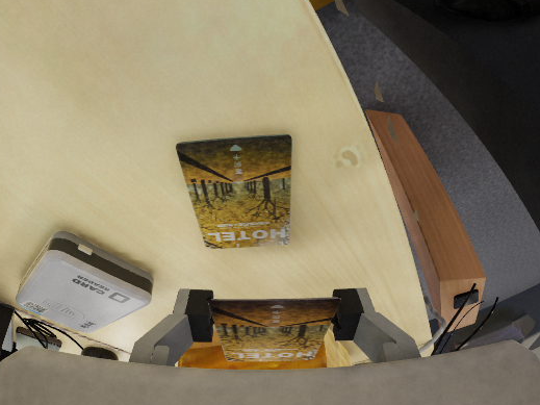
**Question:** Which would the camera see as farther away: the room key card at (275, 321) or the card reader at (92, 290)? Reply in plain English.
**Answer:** Depth comparison of the room key card at (275, 321) and the card reader at (92, 290): the farther is the card reader.

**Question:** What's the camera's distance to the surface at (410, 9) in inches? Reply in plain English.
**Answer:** Looking through the camera, the surface at (410, 9) is about 14.0 inches away.

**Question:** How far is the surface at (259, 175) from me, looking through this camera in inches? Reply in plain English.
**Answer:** The estimated depth of the surface at (259, 175) from the camera is 6.4 inches.

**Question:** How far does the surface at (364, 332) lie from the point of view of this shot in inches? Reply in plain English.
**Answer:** The surface at (364, 332) lies at roughly 4.8 inches from the camera.

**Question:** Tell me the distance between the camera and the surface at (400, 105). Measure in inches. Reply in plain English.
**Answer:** The camera sees the surface at (400, 105) at a depth of 38.1 inches.

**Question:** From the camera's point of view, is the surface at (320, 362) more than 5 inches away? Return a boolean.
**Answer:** true

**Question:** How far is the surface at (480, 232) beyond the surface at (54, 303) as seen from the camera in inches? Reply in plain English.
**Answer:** The depth gap between the surface at (54, 303) and the farther surface at (480, 232) is 52.0 inches.

